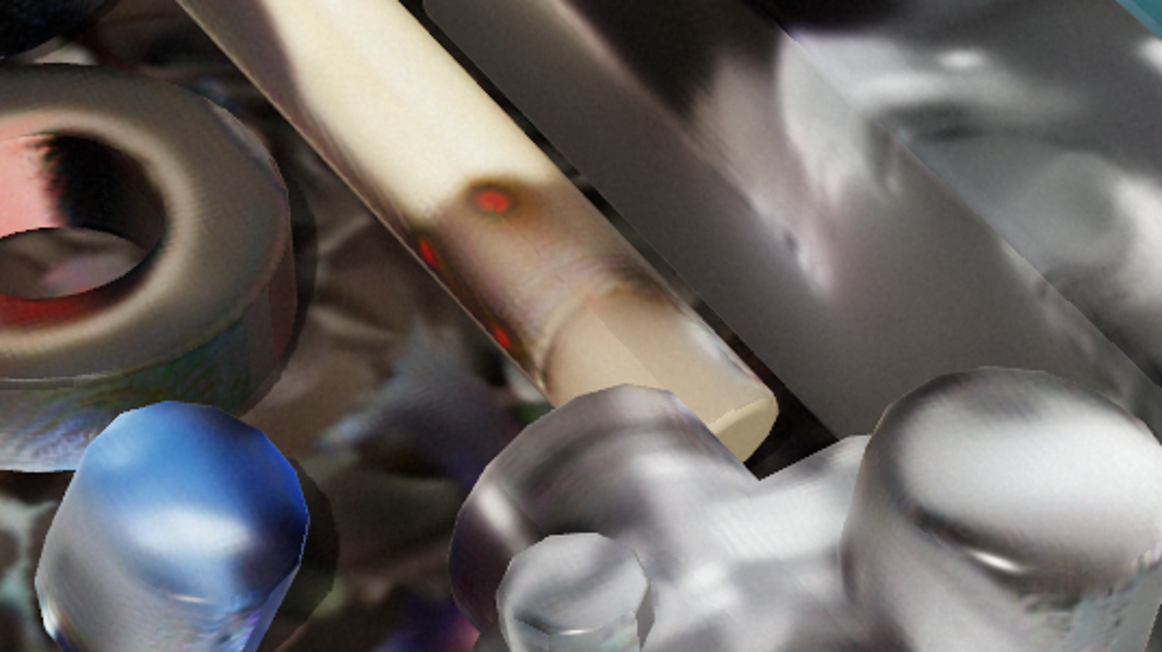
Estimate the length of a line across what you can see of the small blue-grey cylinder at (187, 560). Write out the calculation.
True size ≈ 3.2 cm
Opposite edges: (63, 498), (279, 606)
Size in the image = sqrt((279 - 63)^2 + (606 - 498)^2) = 241 px
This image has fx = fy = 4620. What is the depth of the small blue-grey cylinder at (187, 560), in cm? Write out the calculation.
Depth = focal length * true size / size in the image = 4620 * 3.2 / 241 = 61.3 cm
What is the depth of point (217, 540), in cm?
58.0
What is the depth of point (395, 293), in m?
0.64
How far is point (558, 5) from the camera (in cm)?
64.9
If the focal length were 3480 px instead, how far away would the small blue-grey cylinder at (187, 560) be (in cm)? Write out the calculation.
Depth = focal length * true size / size in the image = 3480 * 3.2 / 241 = 46.2 cm
